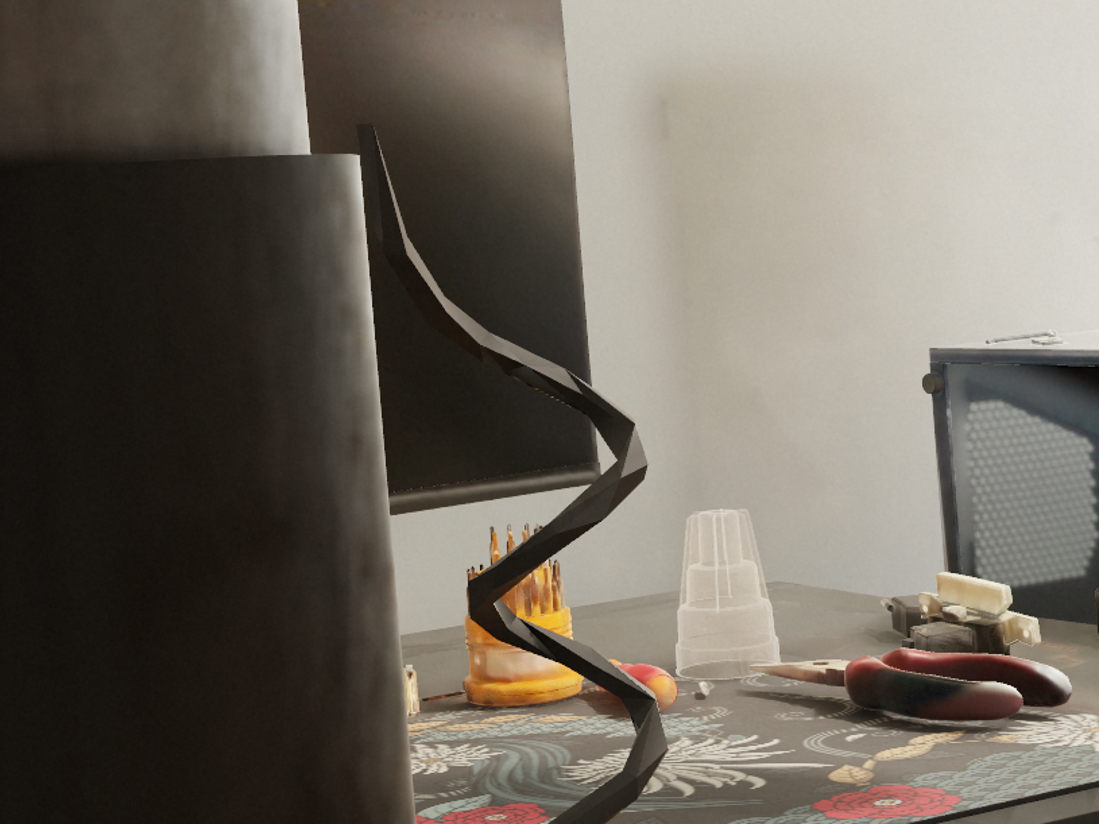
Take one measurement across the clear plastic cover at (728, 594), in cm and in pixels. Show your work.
Physical size: about 8.0 cm
Edges: (728, 509), (728, 678)
Apparent size = 678 - 509 = 169 px
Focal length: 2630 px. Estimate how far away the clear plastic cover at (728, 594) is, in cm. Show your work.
Distance = focal length * physical size / apparent size = 2630 * 8.0 / 169 = 124.5 cm
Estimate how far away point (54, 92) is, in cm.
47.5
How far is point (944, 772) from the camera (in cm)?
102.0
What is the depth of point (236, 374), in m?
0.490
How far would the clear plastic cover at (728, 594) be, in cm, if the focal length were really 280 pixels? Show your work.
Distance = focal length * physical size / apparent size = 280 * 8.0 / 169 = 13.3 cm
